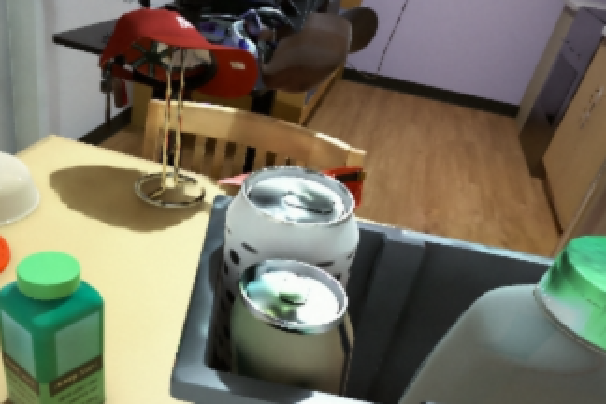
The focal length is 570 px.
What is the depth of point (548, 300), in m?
0.223
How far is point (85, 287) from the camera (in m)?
0.549
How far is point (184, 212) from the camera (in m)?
1.033
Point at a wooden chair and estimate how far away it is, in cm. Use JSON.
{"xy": [315, 146], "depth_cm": 115.4}
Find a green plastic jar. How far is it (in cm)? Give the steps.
Pixel: (62, 350)
Edges: (1, 358), (104, 355)
Apparent size = √((104 − 1)² + (358 − 355)²) = 103 px
True size ≈ 10.3 cm
Distance from the camera = focal length × true size / apparent size = 570 × 10.3 / 103 = 57.0 cm
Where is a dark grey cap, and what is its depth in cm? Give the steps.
Pixel: (305, 73)
Edges: (307, 15), (329, 76)
Apparent size = √((329 − 307)² + (76 − 15)²) = 65 px
True size ≈ 11.2 cm
Distance from the camera = focal length × true size / apparent size = 570 × 11.2 / 65 = 98.2 cm
